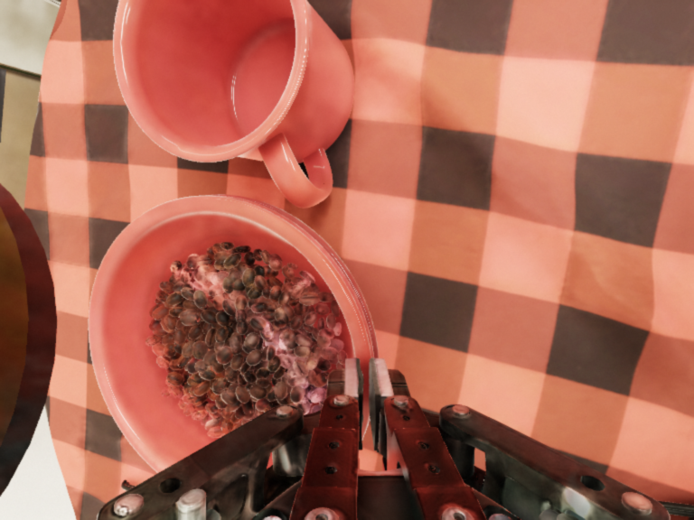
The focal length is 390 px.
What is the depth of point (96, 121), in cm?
28.0
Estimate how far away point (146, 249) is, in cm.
21.4
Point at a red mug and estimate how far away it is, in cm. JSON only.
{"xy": [239, 100], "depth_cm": 24.0}
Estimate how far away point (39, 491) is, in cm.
57.9
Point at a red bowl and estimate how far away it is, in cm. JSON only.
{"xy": [133, 282], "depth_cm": 22.3}
